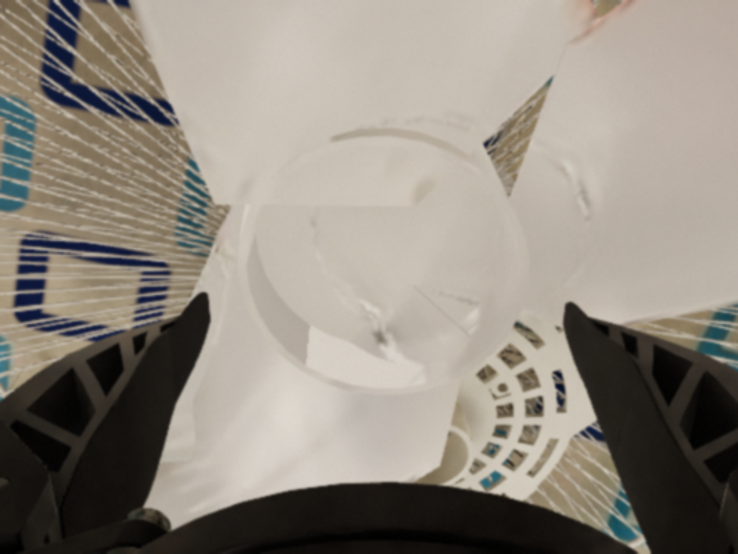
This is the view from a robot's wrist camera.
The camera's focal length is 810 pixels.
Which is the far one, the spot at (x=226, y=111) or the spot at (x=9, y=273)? the spot at (x=9, y=273)
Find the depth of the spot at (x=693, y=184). 7.9 in
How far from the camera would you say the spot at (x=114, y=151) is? 11.0 in
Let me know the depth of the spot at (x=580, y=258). 8.2 in
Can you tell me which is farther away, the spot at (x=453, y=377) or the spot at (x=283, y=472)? the spot at (x=283, y=472)
